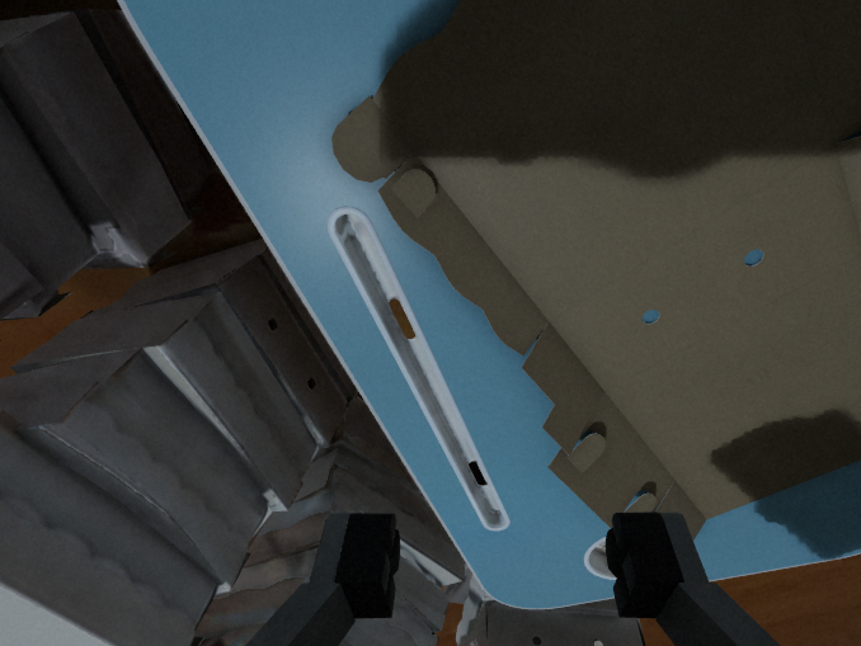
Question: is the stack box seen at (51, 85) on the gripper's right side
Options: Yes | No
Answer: No

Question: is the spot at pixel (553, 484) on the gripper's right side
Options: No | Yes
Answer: Yes

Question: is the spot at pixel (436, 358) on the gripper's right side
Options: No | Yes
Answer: No

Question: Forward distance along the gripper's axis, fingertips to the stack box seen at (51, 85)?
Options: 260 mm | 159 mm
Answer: 260 mm

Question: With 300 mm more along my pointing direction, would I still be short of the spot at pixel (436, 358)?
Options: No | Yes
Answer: No

